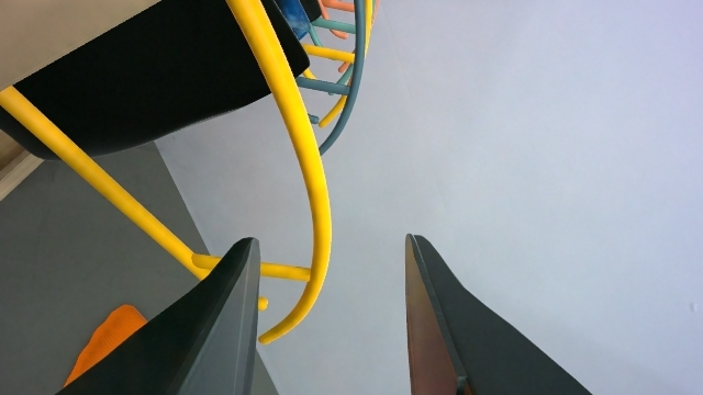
* **the empty yellow hanger at column 277, row 61 distance from viewpoint (mm):** 124
* **the surface at column 433, row 143 camera distance (mm):** 636
* **closer to camera (the dark blue hanger at column 356, row 75 vs the surface at column 46, row 132):** surface at column 46, row 132
* **nearer of the surface at column 662, row 175 and the teal hanger at column 322, row 24:** teal hanger at column 322, row 24
* **the surface at column 603, row 259 range from camera (mm):** 633
* **depth of the surface at column 650, row 236 (mm):** 605
